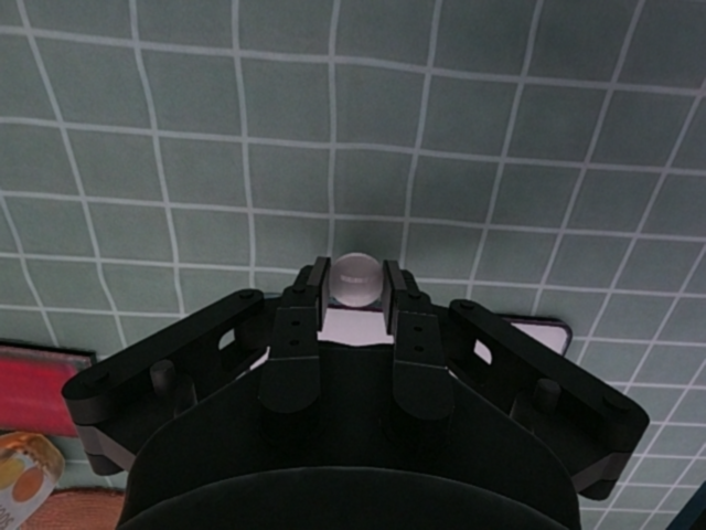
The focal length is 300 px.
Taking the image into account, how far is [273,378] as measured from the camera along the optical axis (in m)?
0.06

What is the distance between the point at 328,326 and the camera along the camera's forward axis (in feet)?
0.67

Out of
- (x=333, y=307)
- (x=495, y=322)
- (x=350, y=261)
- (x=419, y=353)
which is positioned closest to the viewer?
(x=419, y=353)

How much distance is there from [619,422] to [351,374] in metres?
0.06

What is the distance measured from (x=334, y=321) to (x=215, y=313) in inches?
4.41

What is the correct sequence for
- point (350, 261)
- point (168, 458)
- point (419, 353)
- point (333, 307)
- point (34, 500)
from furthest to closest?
point (34, 500), point (333, 307), point (350, 261), point (419, 353), point (168, 458)

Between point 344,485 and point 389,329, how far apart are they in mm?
105

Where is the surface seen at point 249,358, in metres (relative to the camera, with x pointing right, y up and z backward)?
(-0.037, -0.033, -0.109)

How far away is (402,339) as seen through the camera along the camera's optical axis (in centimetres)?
8.1

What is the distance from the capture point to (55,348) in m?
0.21

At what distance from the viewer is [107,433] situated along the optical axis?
66mm

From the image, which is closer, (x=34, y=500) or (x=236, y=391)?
(x=236, y=391)

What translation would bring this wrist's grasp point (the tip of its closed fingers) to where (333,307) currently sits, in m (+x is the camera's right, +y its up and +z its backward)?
(-0.014, -0.020, -0.043)

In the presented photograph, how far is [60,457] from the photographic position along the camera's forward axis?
0.26 metres

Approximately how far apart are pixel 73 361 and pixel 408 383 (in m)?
0.26

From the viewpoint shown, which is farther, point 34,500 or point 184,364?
point 34,500

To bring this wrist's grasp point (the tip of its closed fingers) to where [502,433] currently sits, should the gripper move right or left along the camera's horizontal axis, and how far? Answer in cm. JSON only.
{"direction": "right", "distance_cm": 2.9}

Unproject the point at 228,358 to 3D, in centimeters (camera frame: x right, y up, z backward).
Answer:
(-4.4, -3.3, -10.8)

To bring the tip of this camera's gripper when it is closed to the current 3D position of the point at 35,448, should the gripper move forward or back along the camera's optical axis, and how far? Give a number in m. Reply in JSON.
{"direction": "forward", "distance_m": 0.084}

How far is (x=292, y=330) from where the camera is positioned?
8.3 cm

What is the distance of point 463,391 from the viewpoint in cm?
7.3

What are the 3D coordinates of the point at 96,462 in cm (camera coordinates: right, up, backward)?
(-6.0, -4.6, -7.1)

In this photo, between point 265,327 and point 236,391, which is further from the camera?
point 265,327

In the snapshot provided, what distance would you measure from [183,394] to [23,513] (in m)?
0.29

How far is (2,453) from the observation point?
22.4cm

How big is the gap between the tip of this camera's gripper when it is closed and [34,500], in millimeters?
306
